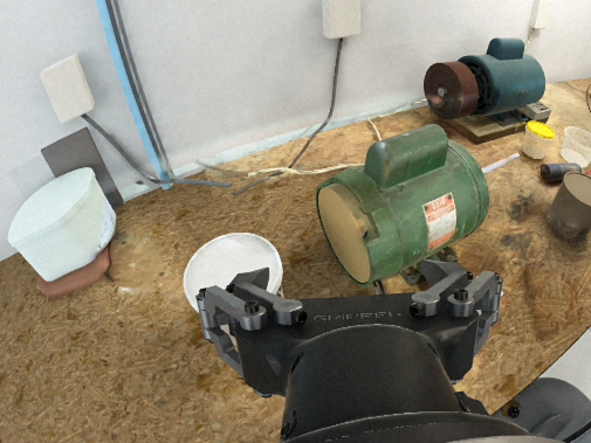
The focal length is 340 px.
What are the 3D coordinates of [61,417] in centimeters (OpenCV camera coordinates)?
(-38.7, 30.4, 39.6)

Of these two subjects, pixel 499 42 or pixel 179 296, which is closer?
pixel 179 296

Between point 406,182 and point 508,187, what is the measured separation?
0.376 m

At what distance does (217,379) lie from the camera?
1.426ft

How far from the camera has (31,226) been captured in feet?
1.678

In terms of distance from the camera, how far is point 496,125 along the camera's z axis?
0.761 metres

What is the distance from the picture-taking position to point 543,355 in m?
0.375

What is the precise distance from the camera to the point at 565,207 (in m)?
0.488

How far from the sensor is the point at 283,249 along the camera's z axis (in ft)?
1.920

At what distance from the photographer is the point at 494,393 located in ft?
1.176

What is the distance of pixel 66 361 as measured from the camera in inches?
18.41

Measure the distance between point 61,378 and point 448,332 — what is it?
0.613 m

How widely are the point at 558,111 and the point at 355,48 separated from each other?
2.470ft

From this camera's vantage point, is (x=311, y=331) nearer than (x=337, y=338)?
No

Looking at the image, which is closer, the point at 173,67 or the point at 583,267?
the point at 583,267

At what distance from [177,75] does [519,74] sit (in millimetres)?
800

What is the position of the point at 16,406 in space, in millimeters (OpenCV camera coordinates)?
(-512, 316, 406)

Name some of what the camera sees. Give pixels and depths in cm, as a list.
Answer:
- green electric motor (430, 196): 41.6 cm
- grey-beige container (581, 193): 46.7 cm
- brown sanding drum (457, 87): 66.3 cm
- white block (43, 226): 50.5 cm
- blue motor (517, 80): 67.4 cm
